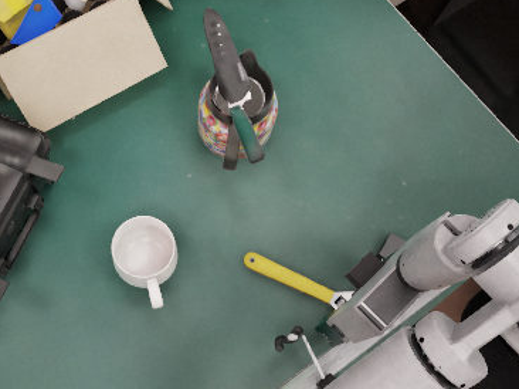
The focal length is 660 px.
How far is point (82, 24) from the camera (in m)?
0.97
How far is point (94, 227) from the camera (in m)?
1.00
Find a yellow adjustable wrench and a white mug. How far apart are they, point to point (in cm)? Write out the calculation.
Yellow adjustable wrench: pixel (253, 260), depth ≈ 97.7 cm
White mug: pixel (132, 244), depth ≈ 98.1 cm
Offset across the image ≈ 18.0 cm
Depth offset = 98.1 − 97.7 = 0.4 cm
Total distance = √(offset across the image² + depth offset²) = √(18.0² + 0.4²) = 18.0 cm
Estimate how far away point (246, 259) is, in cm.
97.6
